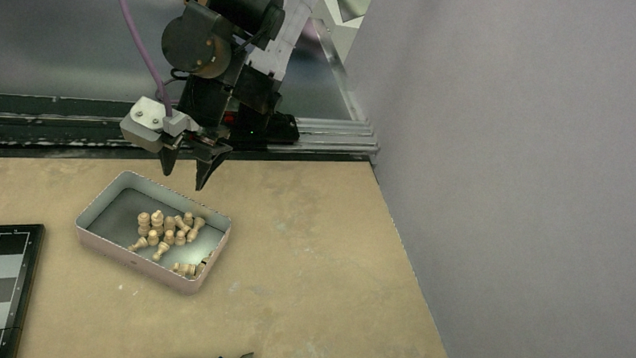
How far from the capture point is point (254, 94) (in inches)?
25.29

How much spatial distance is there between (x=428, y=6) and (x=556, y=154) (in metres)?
0.378

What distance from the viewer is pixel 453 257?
2.137ft

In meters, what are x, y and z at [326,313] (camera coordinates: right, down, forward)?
(0.012, 0.208, 0.600)

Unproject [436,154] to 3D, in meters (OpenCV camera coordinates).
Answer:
(0.214, -0.046, 0.685)

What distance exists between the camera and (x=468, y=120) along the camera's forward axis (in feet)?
2.016

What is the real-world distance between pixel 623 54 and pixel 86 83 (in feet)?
2.756

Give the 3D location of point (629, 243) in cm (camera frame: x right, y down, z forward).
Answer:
(32.9, 6.7, 41.0)

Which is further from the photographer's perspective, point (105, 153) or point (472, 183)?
point (105, 153)

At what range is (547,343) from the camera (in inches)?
19.69

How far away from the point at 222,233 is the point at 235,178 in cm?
12.1

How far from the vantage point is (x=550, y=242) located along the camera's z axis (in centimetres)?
49.2

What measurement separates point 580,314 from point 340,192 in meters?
0.422

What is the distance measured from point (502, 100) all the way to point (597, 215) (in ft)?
0.649

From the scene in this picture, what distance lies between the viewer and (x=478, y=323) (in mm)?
604

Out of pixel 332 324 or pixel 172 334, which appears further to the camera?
pixel 332 324

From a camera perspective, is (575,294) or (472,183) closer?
(575,294)

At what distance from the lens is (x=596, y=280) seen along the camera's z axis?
443 millimetres

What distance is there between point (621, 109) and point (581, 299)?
22.2cm

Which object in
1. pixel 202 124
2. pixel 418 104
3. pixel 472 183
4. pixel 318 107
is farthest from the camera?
pixel 318 107

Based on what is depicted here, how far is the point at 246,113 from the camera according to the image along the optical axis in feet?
2.310

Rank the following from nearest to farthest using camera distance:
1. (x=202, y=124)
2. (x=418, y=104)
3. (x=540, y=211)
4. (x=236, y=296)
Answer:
(x=202, y=124) → (x=540, y=211) → (x=236, y=296) → (x=418, y=104)

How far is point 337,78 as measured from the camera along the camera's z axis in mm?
986
